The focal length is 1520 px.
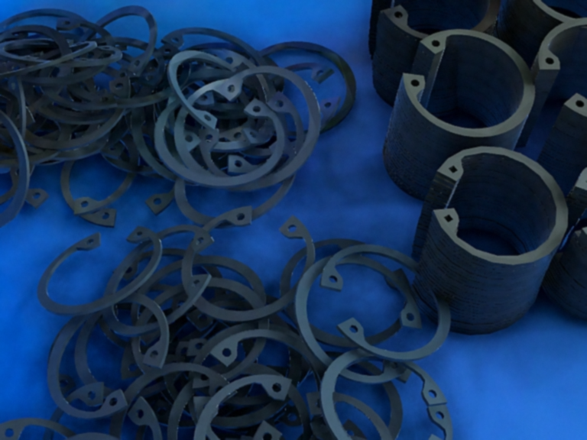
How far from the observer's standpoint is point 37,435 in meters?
0.39

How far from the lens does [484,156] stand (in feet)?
1.27

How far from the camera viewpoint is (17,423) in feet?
1.24

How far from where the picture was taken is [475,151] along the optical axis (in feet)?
1.26

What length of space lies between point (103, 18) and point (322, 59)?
0.214ft

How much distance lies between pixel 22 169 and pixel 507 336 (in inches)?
5.26

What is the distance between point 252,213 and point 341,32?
81mm

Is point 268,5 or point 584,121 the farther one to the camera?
point 268,5

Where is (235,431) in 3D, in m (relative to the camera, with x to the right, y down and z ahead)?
(-0.015, 0.053, 0.384)

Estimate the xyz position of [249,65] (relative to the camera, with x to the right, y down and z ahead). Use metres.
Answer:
(-0.013, -0.044, 0.437)

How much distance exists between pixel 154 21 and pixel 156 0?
0.148 feet

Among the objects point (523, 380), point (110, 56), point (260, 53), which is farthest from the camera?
point (260, 53)

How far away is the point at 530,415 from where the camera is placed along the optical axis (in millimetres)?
384

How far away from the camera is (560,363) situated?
1.283ft

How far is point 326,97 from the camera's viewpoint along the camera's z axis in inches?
17.45

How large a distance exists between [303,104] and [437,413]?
0.11 metres

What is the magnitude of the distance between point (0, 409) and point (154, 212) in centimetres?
6.9

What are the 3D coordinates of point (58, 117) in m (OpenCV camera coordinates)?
(-0.064, -0.028, 0.415)

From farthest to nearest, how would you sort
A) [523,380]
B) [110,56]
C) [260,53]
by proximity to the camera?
[260,53]
[110,56]
[523,380]

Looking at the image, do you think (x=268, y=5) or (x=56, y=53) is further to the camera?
(x=268, y=5)

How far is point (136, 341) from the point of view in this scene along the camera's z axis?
38.5 centimetres

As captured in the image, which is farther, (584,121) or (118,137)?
(118,137)

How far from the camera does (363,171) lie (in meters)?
0.43
